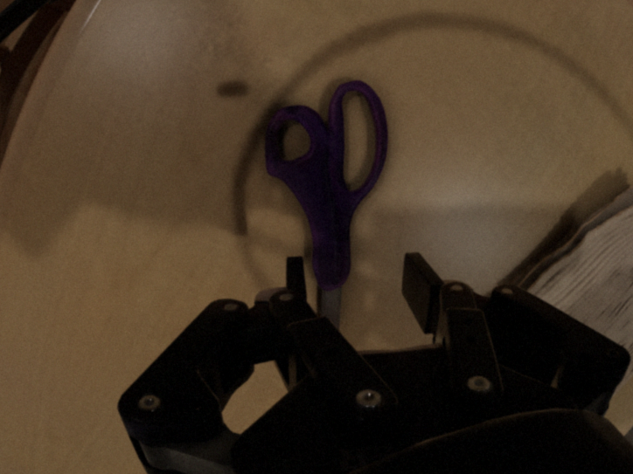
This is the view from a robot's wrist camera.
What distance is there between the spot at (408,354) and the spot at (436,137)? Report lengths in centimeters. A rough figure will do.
~15 cm
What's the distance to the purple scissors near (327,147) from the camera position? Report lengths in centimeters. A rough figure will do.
~19 cm
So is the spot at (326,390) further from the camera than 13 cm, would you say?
no
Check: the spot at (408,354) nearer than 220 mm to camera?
yes
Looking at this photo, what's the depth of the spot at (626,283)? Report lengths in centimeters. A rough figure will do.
~24 cm
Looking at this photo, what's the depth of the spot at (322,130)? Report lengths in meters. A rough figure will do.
~0.19 m
